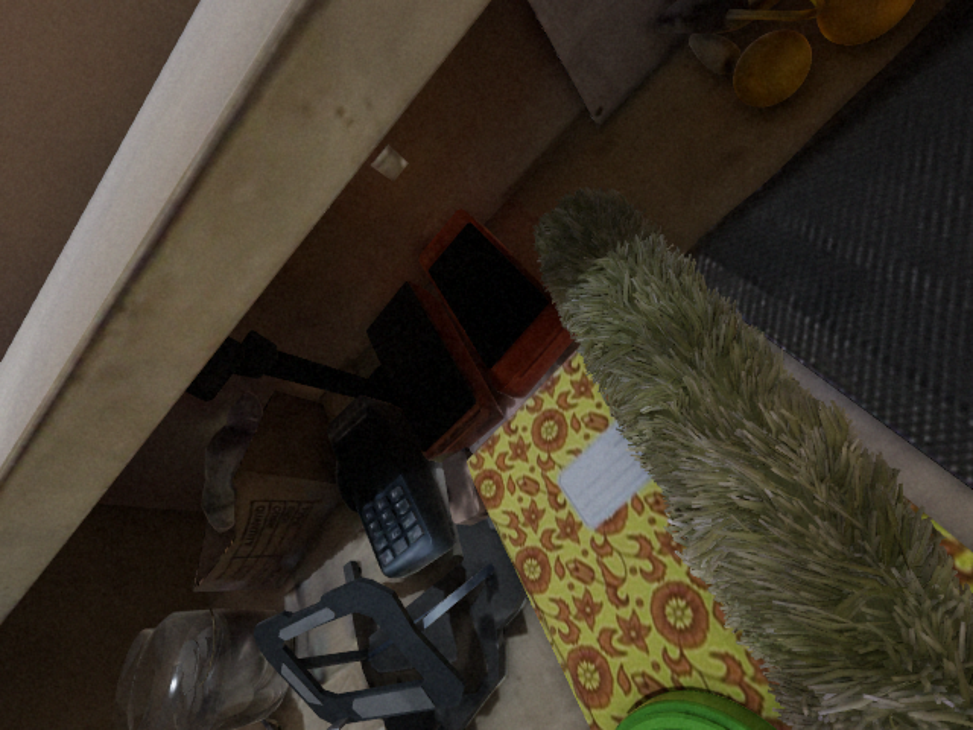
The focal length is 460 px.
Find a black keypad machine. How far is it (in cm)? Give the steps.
Location: (400, 496)
Edges: (357, 396), (424, 567)
Span in the image = √((424 − 357)² + (567 − 396)²) = 184 px
Actual span ≈ 17.3 cm
Depth = focal length × actual span / span in the image = 460 × 17.3 / 184 = 43.2 cm
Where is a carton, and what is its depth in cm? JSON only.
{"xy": [250, 499], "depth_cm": 47.2}
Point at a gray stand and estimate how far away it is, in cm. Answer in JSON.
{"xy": [446, 653], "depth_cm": 36.9}
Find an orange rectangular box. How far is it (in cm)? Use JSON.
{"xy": [485, 286], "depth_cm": 41.9}
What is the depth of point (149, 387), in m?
0.186
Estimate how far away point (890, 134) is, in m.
0.291
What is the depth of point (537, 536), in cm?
33.1
